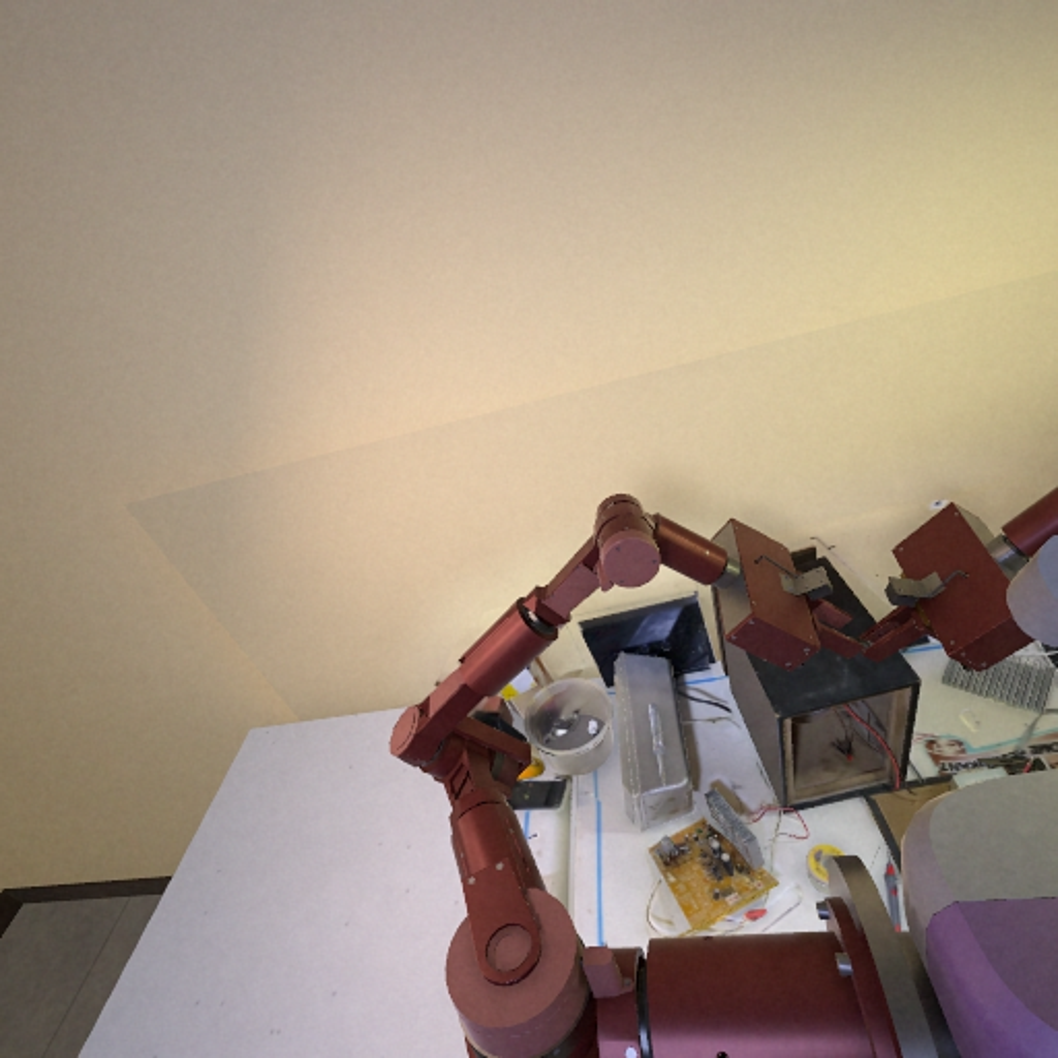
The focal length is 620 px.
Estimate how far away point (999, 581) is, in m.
0.589
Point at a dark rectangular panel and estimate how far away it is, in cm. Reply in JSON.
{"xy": [651, 627], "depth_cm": 106.0}
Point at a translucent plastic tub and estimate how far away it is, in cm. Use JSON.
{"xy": [569, 693], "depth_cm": 108.9}
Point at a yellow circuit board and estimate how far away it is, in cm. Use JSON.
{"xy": [707, 868], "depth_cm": 82.9}
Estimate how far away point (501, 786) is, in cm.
76.0
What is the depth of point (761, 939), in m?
0.391
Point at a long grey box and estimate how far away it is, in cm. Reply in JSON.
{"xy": [637, 685], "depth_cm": 102.3}
